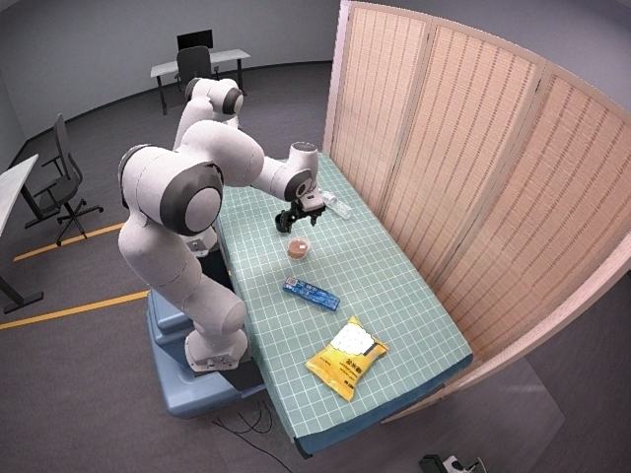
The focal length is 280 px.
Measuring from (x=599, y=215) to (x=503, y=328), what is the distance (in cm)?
66.9

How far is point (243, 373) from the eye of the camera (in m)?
0.976

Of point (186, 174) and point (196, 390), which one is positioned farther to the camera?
point (196, 390)

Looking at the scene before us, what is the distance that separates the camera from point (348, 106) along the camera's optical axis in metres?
1.376

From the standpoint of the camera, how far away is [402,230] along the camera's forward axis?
138.6cm

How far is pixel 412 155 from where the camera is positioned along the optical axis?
1141mm

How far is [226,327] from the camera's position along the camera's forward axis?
567 mm

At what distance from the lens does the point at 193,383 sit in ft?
3.813

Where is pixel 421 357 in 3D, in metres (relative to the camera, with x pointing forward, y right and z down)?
(0.885, 0.376, 0.429)

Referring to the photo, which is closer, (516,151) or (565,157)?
(565,157)

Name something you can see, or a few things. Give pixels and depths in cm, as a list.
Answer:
- yellow snack bag (353, 355): 83.6 cm
- clear water bottle (337, 205): 130.1 cm
- blue long package (321, 295): 99.4 cm

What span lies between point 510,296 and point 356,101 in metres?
1.158

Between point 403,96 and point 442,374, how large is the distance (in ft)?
3.613

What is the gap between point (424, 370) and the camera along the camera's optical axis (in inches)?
33.57

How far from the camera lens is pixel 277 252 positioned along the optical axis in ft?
3.815

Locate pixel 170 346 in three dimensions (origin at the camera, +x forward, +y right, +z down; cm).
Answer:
(96.1, -58.2, 44.0)

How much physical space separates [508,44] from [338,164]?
119.9cm

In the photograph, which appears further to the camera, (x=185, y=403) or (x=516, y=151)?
(x=185, y=403)
